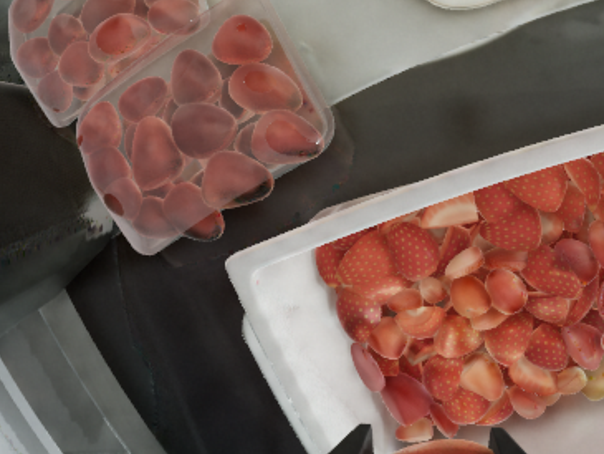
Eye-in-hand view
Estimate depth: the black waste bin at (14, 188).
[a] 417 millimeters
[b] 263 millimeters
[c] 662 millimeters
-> b
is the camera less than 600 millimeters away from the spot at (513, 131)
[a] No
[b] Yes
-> b
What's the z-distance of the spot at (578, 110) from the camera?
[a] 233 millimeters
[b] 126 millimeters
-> a
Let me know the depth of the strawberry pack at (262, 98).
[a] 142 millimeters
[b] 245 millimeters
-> b
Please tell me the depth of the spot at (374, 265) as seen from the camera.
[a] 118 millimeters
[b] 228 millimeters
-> b
